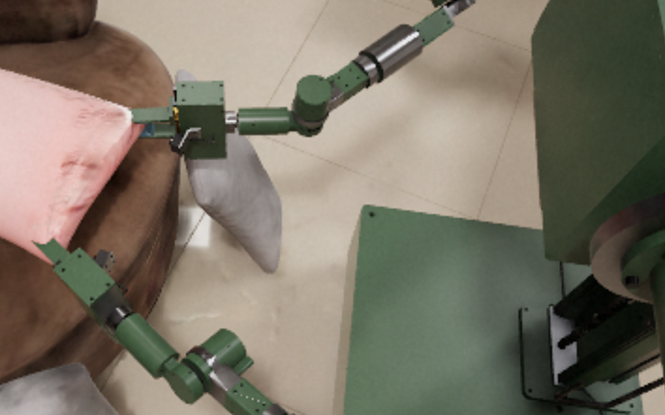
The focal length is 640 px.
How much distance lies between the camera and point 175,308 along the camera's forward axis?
1.377 m

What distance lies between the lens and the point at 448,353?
3.765 ft

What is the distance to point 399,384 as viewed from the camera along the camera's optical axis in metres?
1.109

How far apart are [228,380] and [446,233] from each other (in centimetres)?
61.8

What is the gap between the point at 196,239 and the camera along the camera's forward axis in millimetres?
1466

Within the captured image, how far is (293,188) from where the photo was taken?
1.566 meters

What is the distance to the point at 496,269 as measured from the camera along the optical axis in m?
1.244

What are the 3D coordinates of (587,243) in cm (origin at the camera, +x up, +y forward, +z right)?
(-3.0, 54.9, 20.8)

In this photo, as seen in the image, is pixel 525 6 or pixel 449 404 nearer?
pixel 449 404

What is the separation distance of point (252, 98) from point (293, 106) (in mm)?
722

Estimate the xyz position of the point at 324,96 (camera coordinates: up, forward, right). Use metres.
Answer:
(0.163, 0.956, -0.014)

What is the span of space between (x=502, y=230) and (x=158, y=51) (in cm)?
102.9

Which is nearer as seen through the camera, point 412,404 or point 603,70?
point 603,70

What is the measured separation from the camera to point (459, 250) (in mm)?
1254

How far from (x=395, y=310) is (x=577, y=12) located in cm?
69.0

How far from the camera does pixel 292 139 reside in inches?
64.46

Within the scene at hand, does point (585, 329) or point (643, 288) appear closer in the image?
point (643, 288)

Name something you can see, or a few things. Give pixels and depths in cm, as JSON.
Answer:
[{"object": "pink pillow", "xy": [47, 175], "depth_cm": 87.0}]
